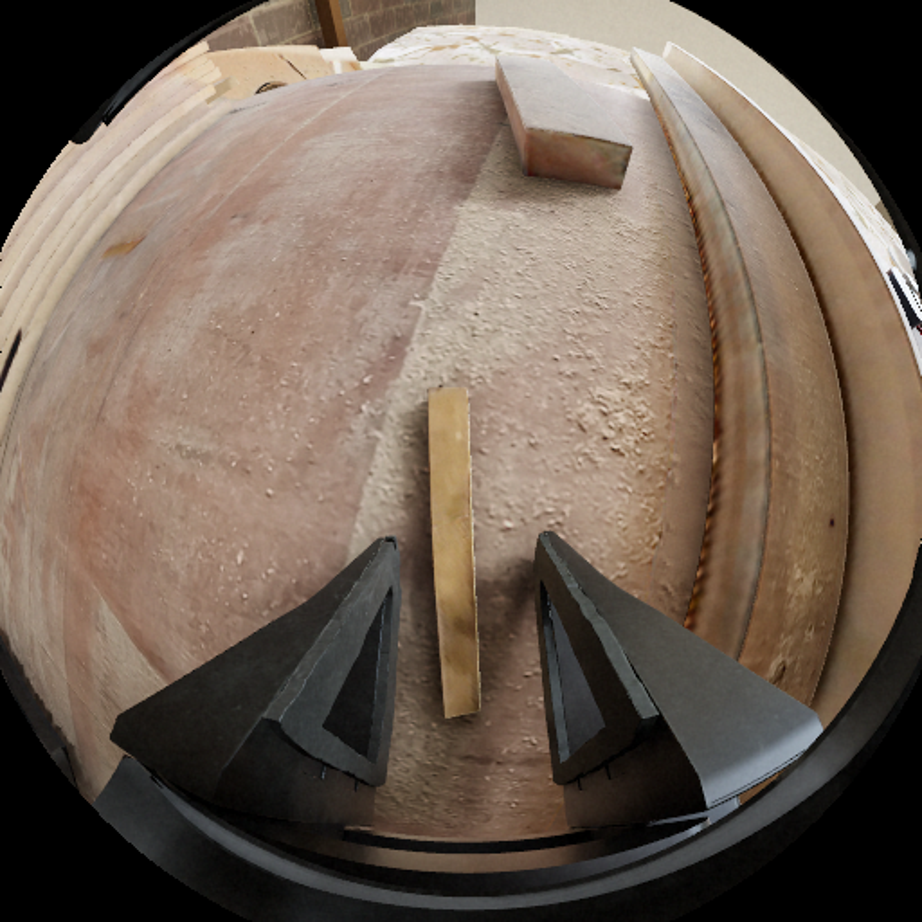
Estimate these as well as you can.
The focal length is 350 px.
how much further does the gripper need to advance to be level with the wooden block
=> Approximately 4.3 in.
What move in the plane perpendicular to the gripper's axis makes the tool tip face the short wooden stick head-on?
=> 0.1 in to the left / 0.4 in up.
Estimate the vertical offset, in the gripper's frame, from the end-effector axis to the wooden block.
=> 6.0 in up.
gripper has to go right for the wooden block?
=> Yes.
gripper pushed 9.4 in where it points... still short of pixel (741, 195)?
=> No.
